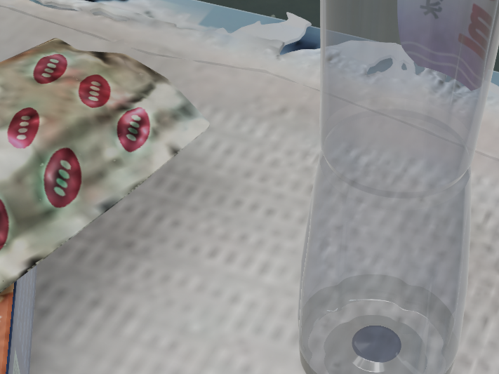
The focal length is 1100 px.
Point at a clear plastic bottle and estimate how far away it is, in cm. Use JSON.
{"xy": [418, 79], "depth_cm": 32.7}
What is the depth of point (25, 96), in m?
0.44
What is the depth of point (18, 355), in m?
0.39
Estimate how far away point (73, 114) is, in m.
0.44
